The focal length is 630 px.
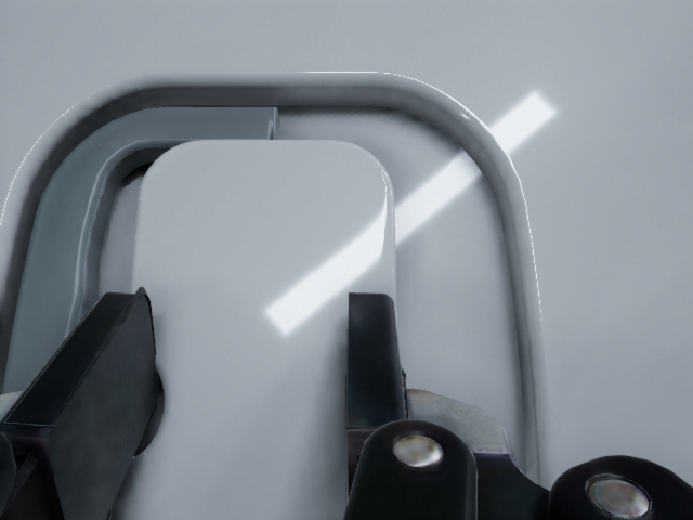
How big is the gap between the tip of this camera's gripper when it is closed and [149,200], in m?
0.035

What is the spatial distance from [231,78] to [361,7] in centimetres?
3.0

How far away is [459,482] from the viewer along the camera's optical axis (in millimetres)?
59

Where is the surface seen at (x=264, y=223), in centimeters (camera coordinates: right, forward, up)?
(-1.5, 11.6, 0.7)

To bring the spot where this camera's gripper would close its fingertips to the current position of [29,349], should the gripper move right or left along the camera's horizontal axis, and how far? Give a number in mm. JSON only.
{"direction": "left", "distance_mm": 41}

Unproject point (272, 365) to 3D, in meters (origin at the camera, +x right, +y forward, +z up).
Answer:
(-0.013, 0.110, -0.018)

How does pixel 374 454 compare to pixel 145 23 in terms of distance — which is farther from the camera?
pixel 145 23

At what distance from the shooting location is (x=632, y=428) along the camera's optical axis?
10.7 cm

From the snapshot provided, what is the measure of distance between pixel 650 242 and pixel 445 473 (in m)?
0.075

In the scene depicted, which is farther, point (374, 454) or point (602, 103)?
point (602, 103)

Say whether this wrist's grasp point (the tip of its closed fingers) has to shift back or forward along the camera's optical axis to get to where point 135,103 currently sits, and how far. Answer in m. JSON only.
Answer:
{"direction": "forward", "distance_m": 0.018}

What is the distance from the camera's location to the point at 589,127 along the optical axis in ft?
0.397

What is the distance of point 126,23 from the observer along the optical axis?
0.126 meters

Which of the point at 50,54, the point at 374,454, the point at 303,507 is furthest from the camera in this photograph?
the point at 50,54

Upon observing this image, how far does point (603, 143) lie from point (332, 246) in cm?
5.5

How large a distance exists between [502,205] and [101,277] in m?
0.079

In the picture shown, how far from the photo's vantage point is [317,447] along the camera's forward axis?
0.106 m

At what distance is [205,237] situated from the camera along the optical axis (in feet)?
0.378

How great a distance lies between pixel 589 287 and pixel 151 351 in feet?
0.254

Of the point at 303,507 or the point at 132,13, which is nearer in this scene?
the point at 303,507

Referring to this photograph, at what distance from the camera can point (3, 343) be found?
0.115 m

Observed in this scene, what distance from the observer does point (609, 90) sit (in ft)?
0.403

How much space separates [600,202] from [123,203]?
92 millimetres

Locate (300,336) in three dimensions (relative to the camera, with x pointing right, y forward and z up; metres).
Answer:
(-0.008, 0.111, -0.013)

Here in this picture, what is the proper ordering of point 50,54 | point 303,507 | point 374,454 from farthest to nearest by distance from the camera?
point 50,54 > point 303,507 > point 374,454

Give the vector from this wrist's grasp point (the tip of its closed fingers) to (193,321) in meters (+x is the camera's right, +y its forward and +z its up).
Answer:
(-0.012, 0.001, 0.005)

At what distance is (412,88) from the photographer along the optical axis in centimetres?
12.4
